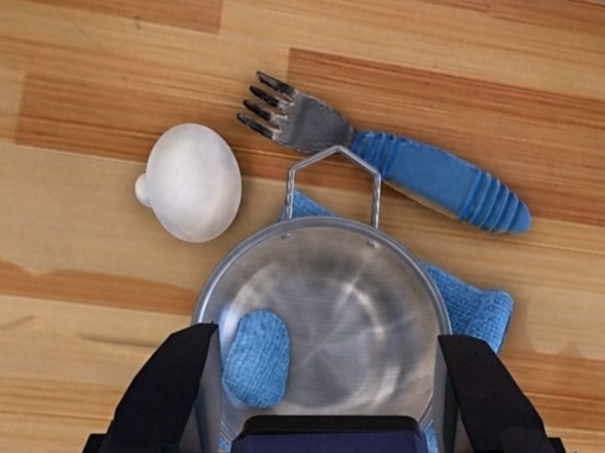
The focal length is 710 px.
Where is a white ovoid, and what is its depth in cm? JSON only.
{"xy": [202, 161], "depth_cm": 26.3}
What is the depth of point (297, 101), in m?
0.307
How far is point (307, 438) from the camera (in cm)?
10.3
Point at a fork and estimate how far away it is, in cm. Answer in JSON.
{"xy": [407, 157], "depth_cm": 29.9}
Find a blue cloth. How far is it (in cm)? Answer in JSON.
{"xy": [267, 352], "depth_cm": 28.2}
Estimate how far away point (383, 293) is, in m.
0.292
